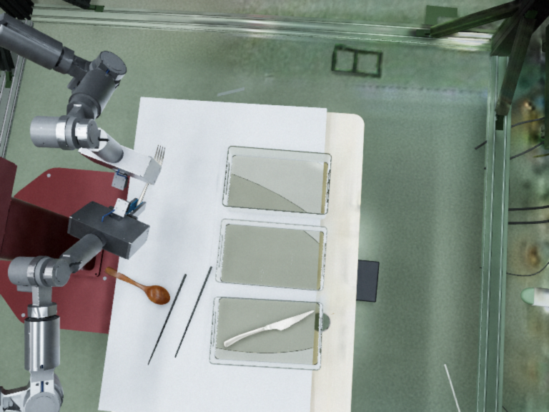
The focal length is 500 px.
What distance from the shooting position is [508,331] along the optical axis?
5.943 ft

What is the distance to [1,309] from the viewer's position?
6.234 ft

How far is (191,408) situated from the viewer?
120.4cm

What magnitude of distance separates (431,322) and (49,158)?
1.61m

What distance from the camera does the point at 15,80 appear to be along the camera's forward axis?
206.7 centimetres

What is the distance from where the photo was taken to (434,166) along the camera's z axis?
1945 mm

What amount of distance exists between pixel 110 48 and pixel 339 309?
4.951 feet

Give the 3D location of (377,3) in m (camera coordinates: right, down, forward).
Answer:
(0.429, -0.847, 2.095)

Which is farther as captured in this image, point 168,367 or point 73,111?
point 168,367

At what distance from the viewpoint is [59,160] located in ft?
6.60

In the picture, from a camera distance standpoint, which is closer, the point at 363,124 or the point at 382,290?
the point at 363,124

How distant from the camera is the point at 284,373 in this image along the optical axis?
1215mm

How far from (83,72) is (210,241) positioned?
1.635ft

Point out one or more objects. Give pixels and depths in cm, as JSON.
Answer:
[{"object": "smoky plastic basket", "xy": [278, 189], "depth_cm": 129.4}, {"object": "brown wooden spoon", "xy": [161, 294], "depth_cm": 125.5}, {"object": "silver knife", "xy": [296, 320], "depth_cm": 123.1}]

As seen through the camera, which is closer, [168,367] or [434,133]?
[168,367]

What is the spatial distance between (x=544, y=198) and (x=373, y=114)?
28.34 inches

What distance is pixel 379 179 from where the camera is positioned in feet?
6.38

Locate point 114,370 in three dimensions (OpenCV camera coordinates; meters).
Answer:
(-0.392, 0.402, 1.223)
